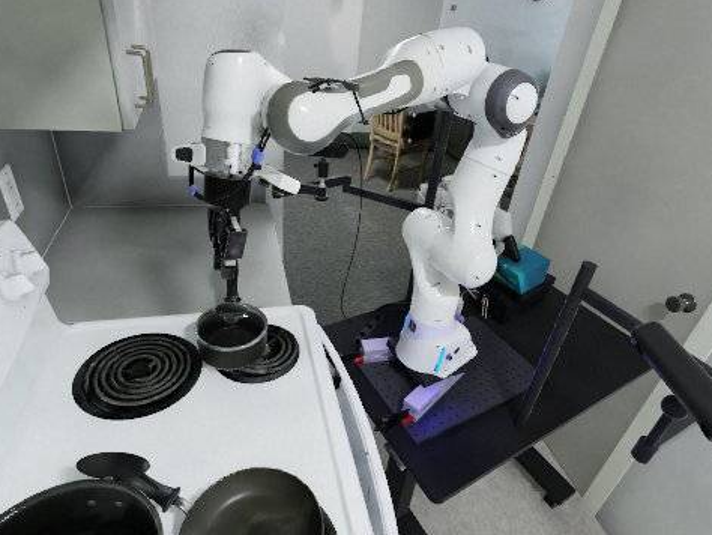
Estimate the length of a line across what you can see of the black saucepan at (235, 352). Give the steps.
Real size ~ 12.9 cm
Edge pixels: (199, 356), (264, 350)
Size in the image = sqrt((264 - 199)**2 + (356 - 350)**2) = 65 px
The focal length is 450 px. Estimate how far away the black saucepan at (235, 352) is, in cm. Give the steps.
Depth = focal length * real size / size in the image = 450 * 12.9 / 65 = 89.3 cm
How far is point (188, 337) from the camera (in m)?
1.018
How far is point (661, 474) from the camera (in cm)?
144.8
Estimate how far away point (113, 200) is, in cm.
146.3
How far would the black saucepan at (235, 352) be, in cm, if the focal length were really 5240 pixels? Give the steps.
Depth = focal length * real size / size in the image = 5240 * 12.9 / 65 = 1039.9 cm
